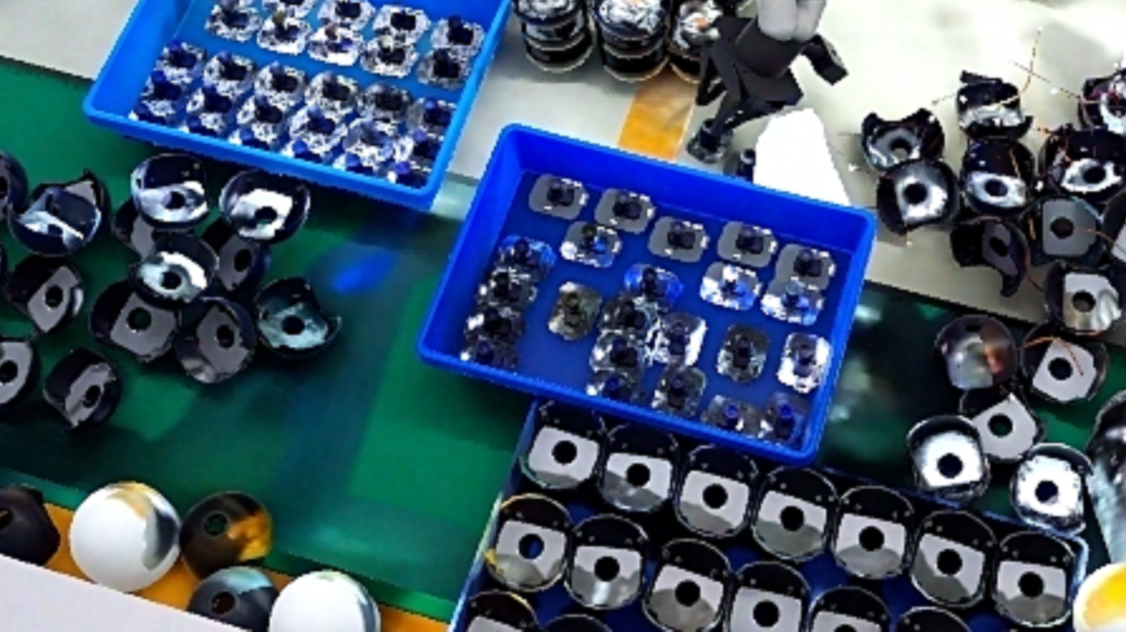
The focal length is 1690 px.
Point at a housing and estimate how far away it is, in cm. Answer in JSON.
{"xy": [1109, 288], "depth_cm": 165.7}
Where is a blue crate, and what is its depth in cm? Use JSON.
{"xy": [159, 23], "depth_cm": 180.7}
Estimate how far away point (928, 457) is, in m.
1.59
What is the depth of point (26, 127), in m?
1.81
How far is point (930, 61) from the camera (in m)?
1.81
